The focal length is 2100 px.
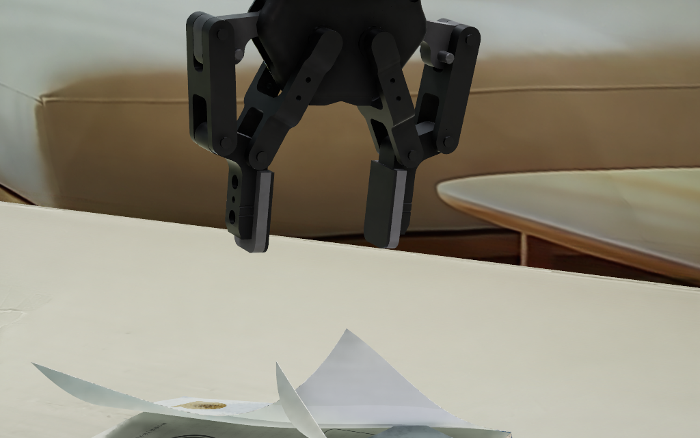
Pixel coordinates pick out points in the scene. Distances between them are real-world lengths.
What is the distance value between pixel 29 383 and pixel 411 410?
1.103ft

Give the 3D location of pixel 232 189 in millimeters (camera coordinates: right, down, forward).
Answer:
(-52, -13, 933)

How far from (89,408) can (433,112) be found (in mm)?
362

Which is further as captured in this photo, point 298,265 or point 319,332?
point 298,265

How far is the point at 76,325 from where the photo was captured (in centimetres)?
137.5

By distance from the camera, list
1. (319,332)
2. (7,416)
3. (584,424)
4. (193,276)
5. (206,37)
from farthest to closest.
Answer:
(193,276) → (319,332) → (7,416) → (584,424) → (206,37)

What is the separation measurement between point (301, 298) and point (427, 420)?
0.341 meters

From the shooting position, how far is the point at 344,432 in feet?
3.677

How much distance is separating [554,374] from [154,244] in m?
0.400

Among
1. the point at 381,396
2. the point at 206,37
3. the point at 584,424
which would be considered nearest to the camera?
the point at 206,37

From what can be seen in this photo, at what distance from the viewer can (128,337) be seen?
134.6cm

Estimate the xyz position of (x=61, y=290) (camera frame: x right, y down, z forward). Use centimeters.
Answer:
(-19.8, 4.9, 144.3)

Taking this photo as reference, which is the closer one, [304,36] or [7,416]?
[304,36]

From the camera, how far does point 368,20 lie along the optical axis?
0.930 meters

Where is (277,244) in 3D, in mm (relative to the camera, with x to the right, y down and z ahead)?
(-51, 18, 1492)

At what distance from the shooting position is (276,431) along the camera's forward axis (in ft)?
3.705

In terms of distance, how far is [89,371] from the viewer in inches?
51.03

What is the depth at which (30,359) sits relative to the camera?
1.324 meters

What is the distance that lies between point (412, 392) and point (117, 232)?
0.573 m

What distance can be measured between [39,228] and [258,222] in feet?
2.235

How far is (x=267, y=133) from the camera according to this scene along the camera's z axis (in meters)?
0.918

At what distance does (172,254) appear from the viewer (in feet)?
4.897

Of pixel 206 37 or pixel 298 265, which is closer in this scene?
pixel 206 37
